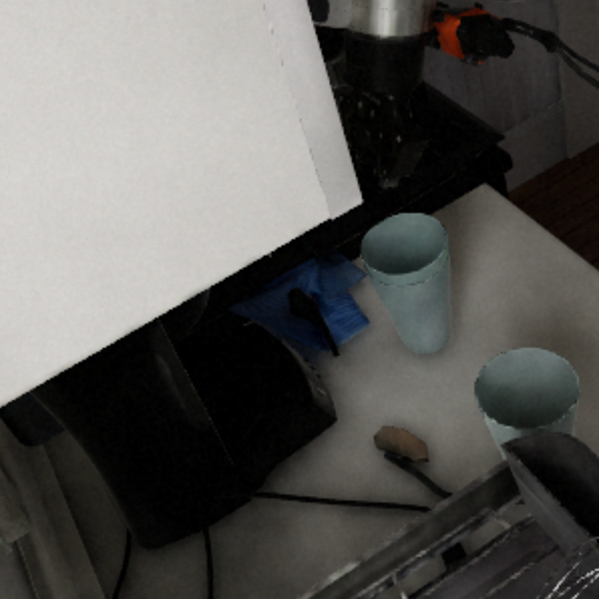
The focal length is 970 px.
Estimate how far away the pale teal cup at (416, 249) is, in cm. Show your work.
True size: about 9.2 cm
Edge pixels: (360, 249), (448, 249)
Size in pixels = 448 - 360 = 88 px
Distance from the camera = focal length * true size / size in pixels = 970 * 9.2 / 88 = 101.4 cm
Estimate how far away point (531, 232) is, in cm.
112.6
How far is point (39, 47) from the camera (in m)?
0.394
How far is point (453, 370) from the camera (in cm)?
102.0
